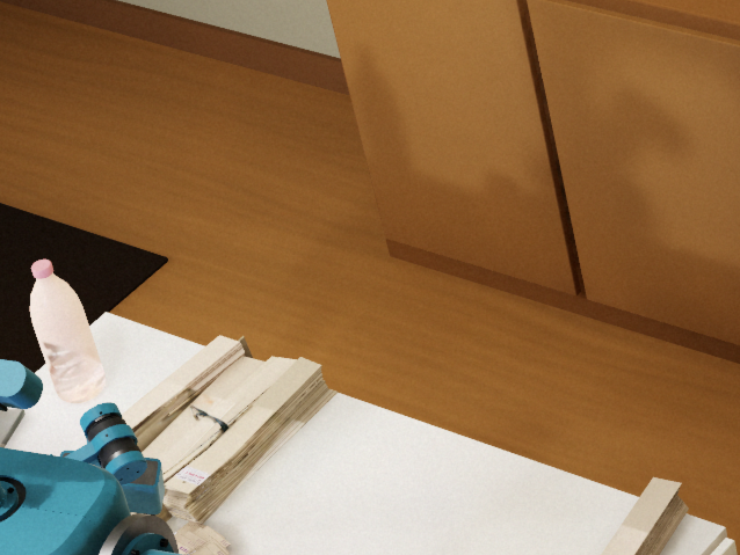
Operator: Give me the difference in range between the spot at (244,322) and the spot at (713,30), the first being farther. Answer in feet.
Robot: 2.7 ft.
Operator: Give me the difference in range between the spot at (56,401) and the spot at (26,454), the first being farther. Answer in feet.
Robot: 3.9 ft.
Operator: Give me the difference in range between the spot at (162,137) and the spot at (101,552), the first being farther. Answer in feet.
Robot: 9.0 ft.
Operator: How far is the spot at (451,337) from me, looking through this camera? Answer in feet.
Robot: 17.5 ft.
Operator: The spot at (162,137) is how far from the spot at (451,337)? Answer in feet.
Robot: 3.3 ft.
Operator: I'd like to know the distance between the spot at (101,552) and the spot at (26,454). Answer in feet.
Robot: 0.6 ft.
